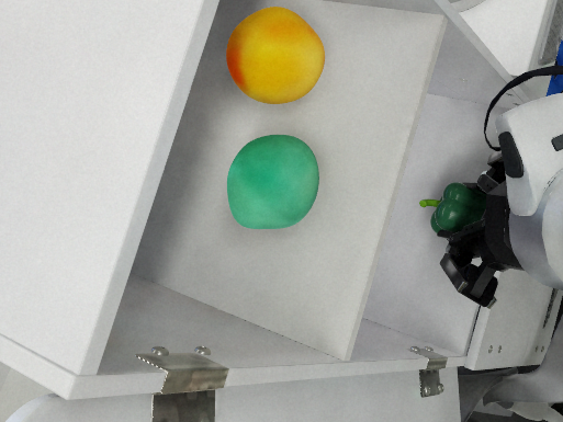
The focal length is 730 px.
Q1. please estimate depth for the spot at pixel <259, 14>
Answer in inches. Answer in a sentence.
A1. The camera depth at the spot at pixel <259, 14> is 19.0 inches.

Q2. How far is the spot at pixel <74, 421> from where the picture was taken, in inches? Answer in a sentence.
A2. In this image, the depth of the spot at pixel <74, 421> is roughly 11.7 inches.

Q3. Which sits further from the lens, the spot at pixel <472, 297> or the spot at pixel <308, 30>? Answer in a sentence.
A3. Between the spot at pixel <308, 30> and the spot at pixel <472, 297>, the object deeper in the scene is the spot at pixel <472, 297>.

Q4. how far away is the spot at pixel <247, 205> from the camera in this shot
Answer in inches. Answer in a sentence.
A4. Relative to the camera, the spot at pixel <247, 205> sits at a depth of 17.9 inches.

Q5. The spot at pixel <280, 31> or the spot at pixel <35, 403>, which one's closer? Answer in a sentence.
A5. Between the spot at pixel <280, 31> and the spot at pixel <35, 403>, the nearer to the camera turns out to be the spot at pixel <35, 403>.

